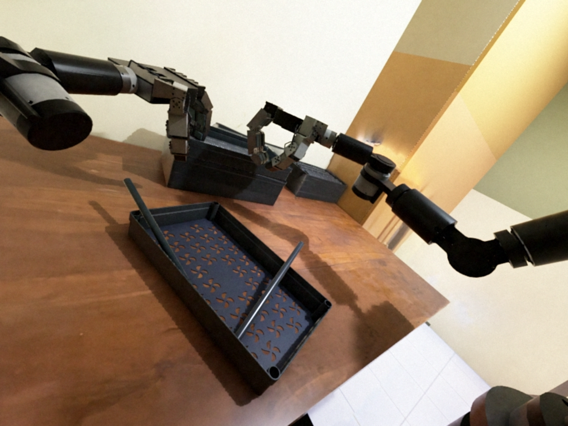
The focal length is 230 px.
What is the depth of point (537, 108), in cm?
139.8
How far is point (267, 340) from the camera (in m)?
0.363
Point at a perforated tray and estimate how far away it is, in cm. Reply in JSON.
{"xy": [223, 275], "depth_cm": 43.5}
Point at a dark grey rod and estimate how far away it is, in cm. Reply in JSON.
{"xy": [252, 318], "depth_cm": 35.8}
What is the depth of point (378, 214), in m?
1.097
